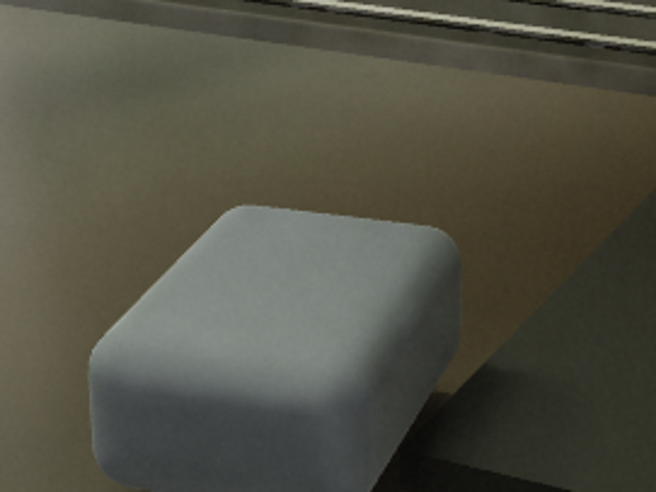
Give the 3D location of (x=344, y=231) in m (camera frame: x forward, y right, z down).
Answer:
(0.358, 0.003, -0.003)

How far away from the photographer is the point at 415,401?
340 millimetres

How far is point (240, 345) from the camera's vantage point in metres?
0.318

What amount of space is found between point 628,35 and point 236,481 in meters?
0.265

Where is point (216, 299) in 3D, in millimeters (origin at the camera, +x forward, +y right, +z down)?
(333, -18, 9)

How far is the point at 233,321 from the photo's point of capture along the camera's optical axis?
325 mm

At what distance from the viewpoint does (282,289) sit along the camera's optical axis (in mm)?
336

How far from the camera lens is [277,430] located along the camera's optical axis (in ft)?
1.027

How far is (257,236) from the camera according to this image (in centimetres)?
35.6

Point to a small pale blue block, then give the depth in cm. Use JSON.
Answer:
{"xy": [291, 379], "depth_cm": 31.1}

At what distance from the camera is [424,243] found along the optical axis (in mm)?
354

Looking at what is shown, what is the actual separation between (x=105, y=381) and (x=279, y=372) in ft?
0.092

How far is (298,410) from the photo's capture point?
311 mm
